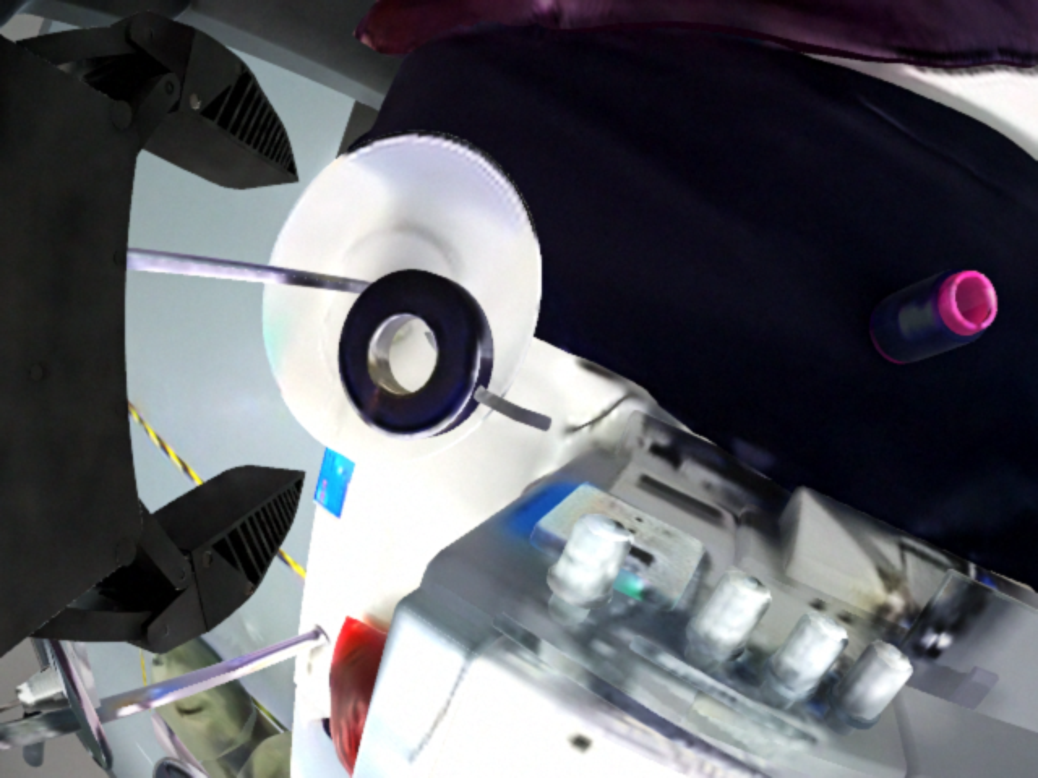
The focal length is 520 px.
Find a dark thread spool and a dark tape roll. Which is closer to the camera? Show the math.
Dark thread spool: pixel (952, 312), depth: about 14.5 cm
Dark tape roll: pixel (458, 318), depth: about 24.3 cm
Depths: 14.5 < 24.3
Closer: dark thread spool
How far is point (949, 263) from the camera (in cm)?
21.9
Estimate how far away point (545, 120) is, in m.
0.308
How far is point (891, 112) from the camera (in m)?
0.224
